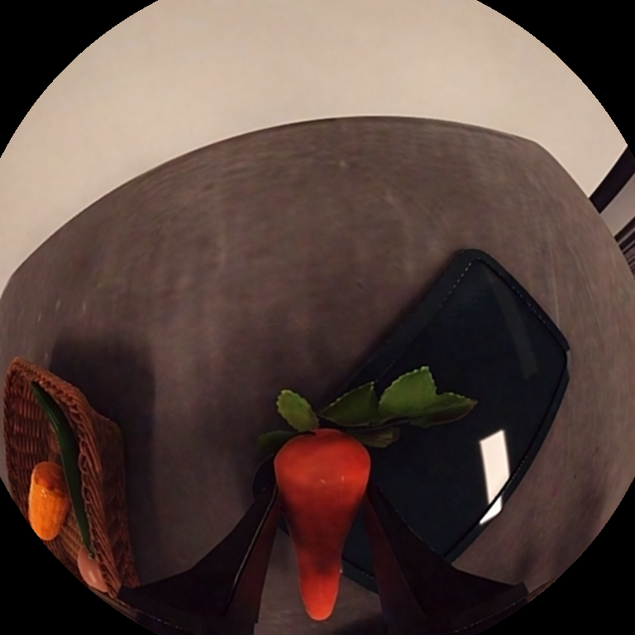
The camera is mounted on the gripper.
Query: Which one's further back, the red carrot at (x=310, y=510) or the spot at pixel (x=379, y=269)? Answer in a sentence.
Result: Of the red carrot at (x=310, y=510) and the spot at pixel (x=379, y=269), the more remote from the camera is the spot at pixel (x=379, y=269).
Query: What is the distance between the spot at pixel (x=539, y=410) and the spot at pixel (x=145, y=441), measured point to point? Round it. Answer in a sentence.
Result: Between the spot at pixel (x=539, y=410) and the spot at pixel (x=145, y=441), the distance is 32 cm.
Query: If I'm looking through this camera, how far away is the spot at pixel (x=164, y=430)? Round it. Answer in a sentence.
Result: Looking through the camera, the spot at pixel (x=164, y=430) is about 15 cm away.
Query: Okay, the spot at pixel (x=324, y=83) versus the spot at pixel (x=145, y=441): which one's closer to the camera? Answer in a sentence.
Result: Between the spot at pixel (x=324, y=83) and the spot at pixel (x=145, y=441), the one closer to the camera is the spot at pixel (x=145, y=441).
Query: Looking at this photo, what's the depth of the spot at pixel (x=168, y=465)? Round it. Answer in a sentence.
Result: The spot at pixel (x=168, y=465) lies at roughly 14 cm from the camera.
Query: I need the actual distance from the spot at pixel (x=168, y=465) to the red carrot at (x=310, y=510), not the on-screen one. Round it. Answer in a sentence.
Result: As the crow flies, the spot at pixel (x=168, y=465) to the red carrot at (x=310, y=510) is 13 cm.
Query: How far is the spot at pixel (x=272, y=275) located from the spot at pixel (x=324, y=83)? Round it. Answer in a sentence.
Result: The real-world distance between the spot at pixel (x=272, y=275) and the spot at pixel (x=324, y=83) is approximately 29 cm.
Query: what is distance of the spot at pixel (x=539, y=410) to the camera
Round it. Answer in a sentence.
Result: The depth of the spot at pixel (x=539, y=410) is 13 cm.
